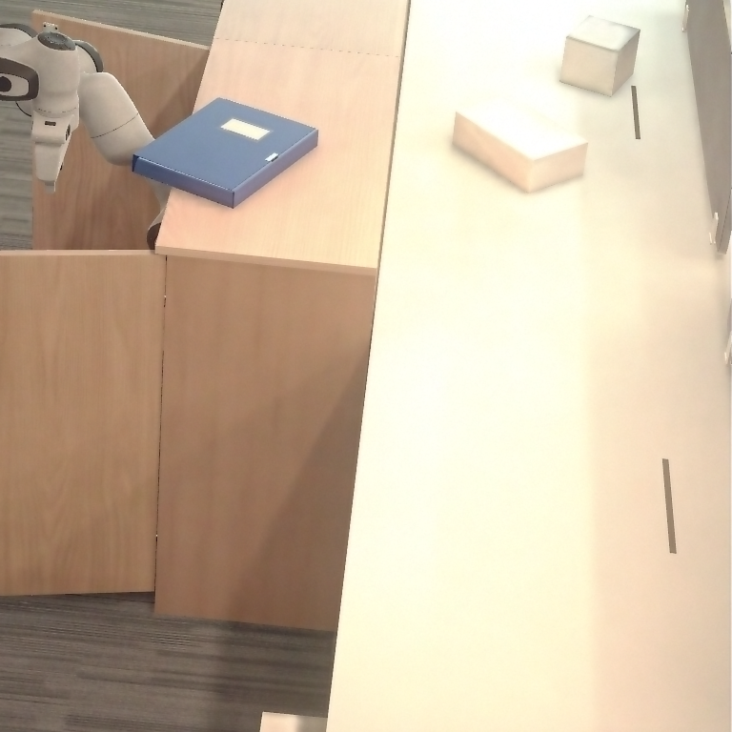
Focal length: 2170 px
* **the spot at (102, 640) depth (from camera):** 4.42 meters
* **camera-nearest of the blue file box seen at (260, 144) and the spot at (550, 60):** The blue file box seen at (260, 144)
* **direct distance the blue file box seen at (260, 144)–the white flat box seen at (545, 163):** 0.66 meters
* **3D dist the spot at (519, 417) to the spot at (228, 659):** 0.90 meters
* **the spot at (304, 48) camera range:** 4.74 meters
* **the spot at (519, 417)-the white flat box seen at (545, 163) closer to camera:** The spot at (519, 417)
